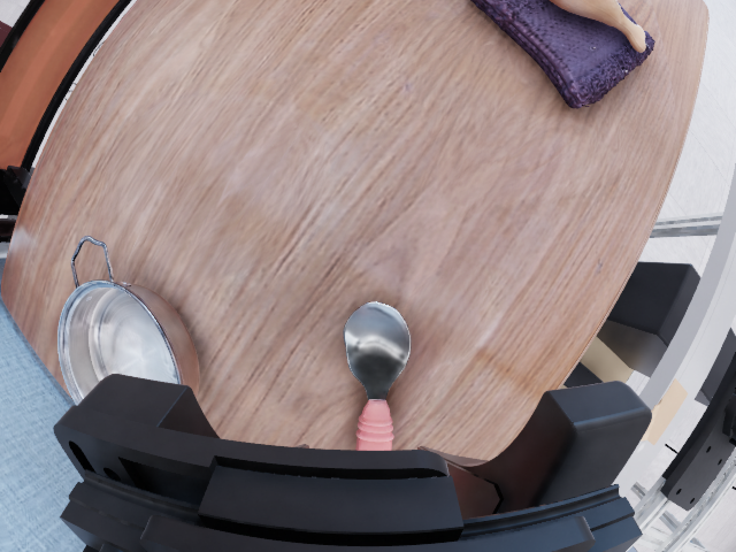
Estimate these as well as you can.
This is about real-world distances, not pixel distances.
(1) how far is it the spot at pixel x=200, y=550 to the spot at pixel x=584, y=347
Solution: approx 19.6 cm
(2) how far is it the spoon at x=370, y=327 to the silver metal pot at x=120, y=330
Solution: approx 15.5 cm
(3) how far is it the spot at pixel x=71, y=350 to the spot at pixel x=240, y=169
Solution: approx 15.4 cm
